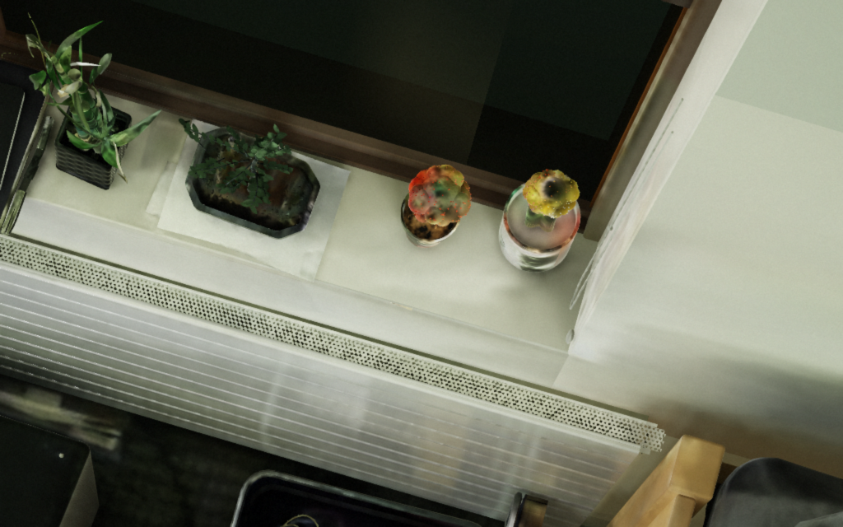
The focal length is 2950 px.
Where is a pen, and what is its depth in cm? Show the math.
Position in the image: (47, 130)
Endpoints: (5, 235), (52, 117)
Size in the image = sqrt((52 - 5)**2 + (235 - 117)**2) = 127 px
True size ~ 14.0 cm
Depth = focal length * true size / size in the image = 2950 * 14.0 / 127 = 325.2 cm
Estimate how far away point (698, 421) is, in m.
3.342
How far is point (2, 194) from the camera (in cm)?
319.4
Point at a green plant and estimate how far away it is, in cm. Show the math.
Position in the image: (266, 193)
Endpoints: (187, 176), (320, 184)
Size in the image = sqrt((320 - 187)**2 + (184 - 176)**2) = 133 px
True size ~ 14.3 cm
Depth = focal length * true size / size in the image = 2950 * 14.3 / 133 = 317.2 cm
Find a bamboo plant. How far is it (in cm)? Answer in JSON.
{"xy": [98, 140], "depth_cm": 313.3}
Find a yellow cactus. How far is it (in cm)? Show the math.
Position in the image: (548, 193)
Endpoints: (503, 211), (577, 229)
Size in the image = sqrt((577 - 503)**2 + (229 - 211)**2) = 76 px
True size ~ 8.1 cm
Depth = focal length * true size / size in the image = 2950 * 8.1 / 76 = 314.4 cm
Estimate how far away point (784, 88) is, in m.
2.177
